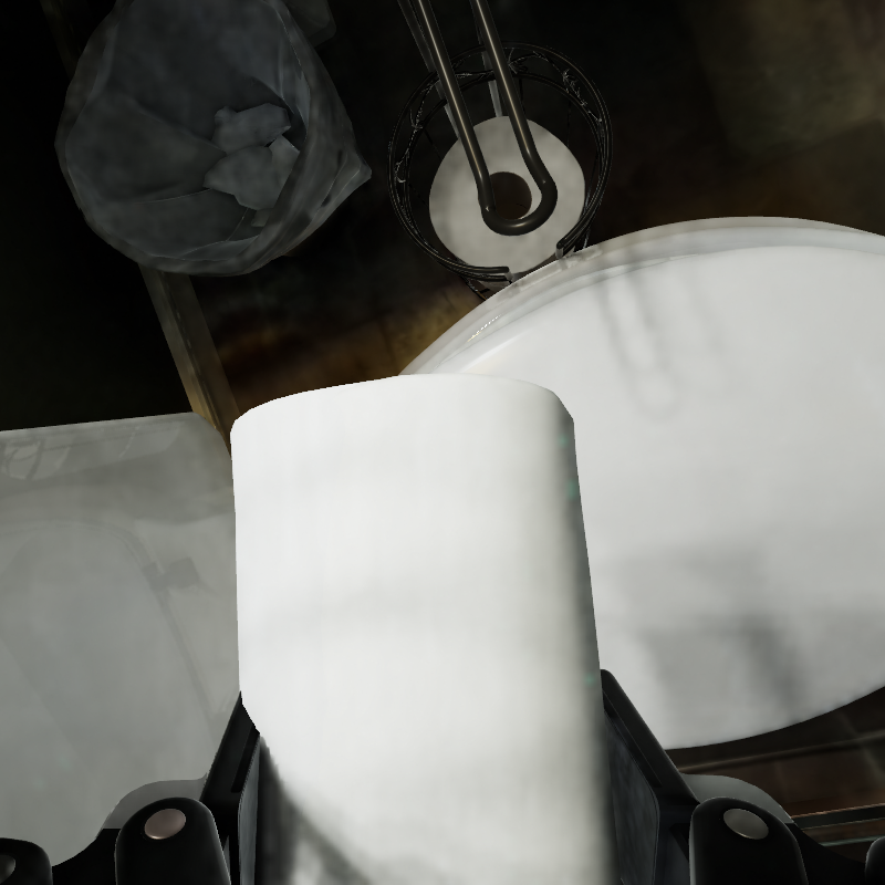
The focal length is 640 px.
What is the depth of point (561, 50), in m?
0.79
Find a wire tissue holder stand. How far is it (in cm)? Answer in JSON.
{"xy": [436, 47], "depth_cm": 24.0}
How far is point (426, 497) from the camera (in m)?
0.10
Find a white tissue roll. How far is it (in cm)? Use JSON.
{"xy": [439, 756], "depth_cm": 8.8}
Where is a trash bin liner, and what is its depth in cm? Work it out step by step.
Location: (117, 106)
Edges: (71, 192), (323, 66)
Apparent span = sqrt((323 - 71)^2 + (192 - 66)^2) = 282 px
Real span: about 28.4 cm
Depth = focal length * real span / apparent span = 640 * 28.4 / 282 = 64.5 cm
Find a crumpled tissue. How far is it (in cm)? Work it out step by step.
Location: (236, 179)
Edges: (235, 198), (261, 146)
Apparent span = sqrt((261 - 235)^2 + (198 - 146)^2) = 58 px
Real span: about 6.6 cm
Depth = focal length * real span / apparent span = 640 * 6.6 / 58 = 72.8 cm
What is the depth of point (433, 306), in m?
0.87
